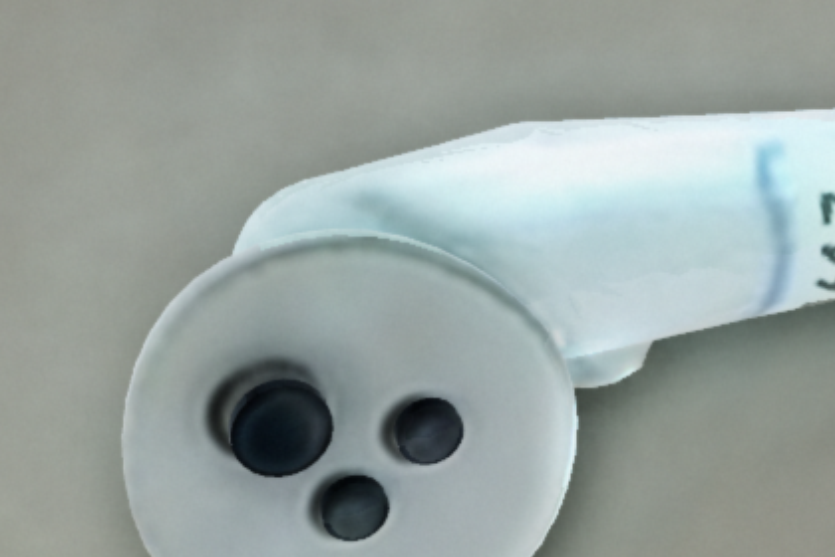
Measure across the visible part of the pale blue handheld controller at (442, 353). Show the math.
Actual span ≈ 10.8 cm
Opposite edges: (153, 556), (790, 111)
Span in the image = √((790 - 153)² + (556 - 111)²) = 777 px
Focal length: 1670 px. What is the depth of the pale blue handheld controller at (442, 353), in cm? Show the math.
Depth = focal length · actual span / span in the image = 1670 · 10.8 / 777 = 23.2 cm
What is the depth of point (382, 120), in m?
0.270
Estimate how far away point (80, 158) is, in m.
0.265
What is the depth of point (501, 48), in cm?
27.5
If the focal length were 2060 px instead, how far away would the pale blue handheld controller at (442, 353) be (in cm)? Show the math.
Depth = focal length · actual span / span in the image = 2060 · 10.8 / 777 = 28.6 cm
